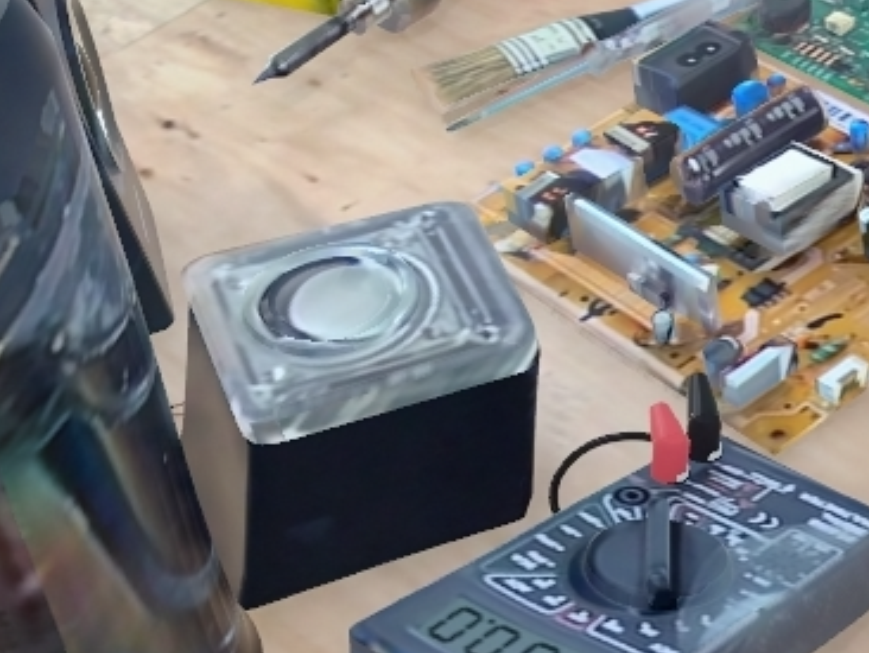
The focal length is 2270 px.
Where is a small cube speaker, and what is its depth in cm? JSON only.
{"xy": [324, 366], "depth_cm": 55.4}
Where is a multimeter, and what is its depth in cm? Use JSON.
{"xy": [502, 642], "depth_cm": 49.7}
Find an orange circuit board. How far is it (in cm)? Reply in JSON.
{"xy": [784, 236], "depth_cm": 66.0}
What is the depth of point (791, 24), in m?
0.758
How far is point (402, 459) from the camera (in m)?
0.567
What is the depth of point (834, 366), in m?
0.613
